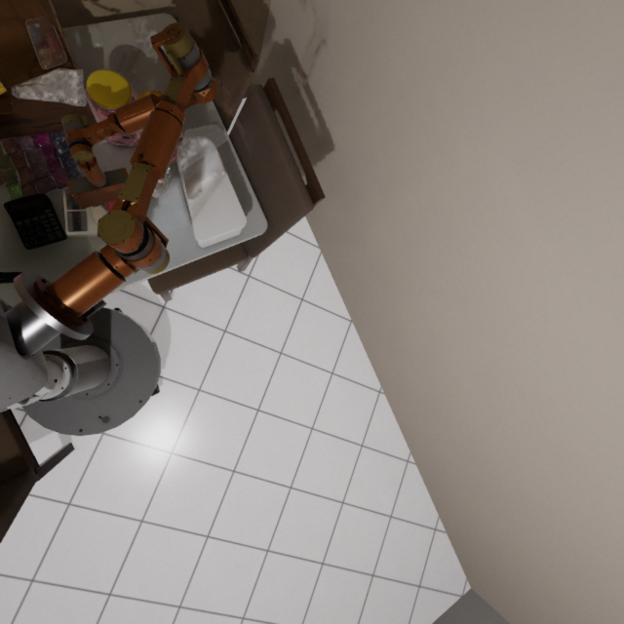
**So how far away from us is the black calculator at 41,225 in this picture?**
Approx. 111.3 centimetres.

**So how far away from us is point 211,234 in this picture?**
Approx. 116.8 centimetres.

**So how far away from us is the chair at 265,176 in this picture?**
Approx. 128.0 centimetres.

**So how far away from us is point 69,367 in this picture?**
Approx. 111.5 centimetres.

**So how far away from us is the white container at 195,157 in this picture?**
Approx. 116.7 centimetres.

